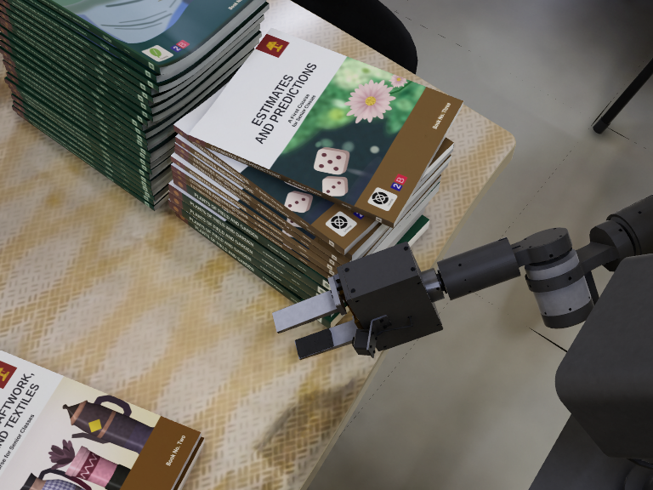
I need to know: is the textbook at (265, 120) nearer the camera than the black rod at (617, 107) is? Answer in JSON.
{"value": true}

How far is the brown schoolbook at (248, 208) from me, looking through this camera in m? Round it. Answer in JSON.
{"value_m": 1.2}

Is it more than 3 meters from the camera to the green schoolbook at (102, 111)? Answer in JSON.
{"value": false}

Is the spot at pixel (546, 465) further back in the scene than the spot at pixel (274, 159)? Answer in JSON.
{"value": false}

